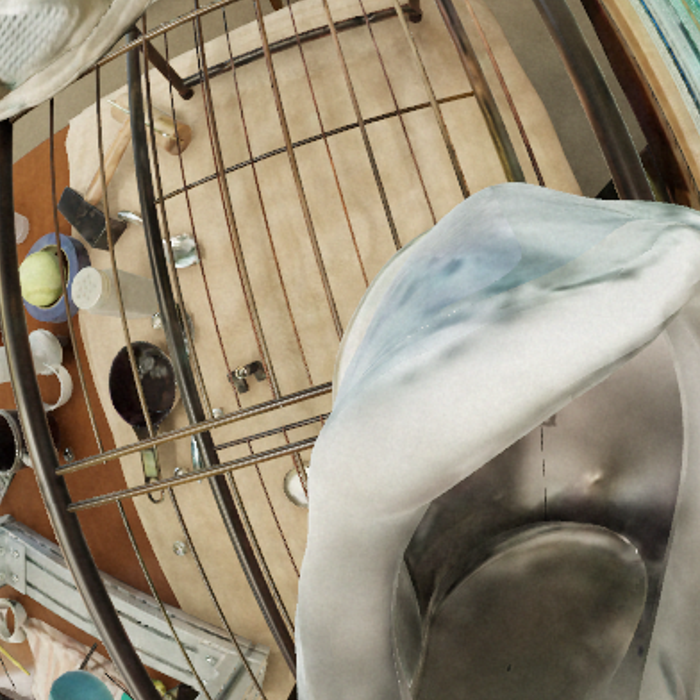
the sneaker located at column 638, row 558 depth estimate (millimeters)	85
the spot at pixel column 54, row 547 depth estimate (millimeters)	556
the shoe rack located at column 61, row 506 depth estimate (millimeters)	201
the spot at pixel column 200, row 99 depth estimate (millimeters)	538
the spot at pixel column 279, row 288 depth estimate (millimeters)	514
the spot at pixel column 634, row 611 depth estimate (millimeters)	88
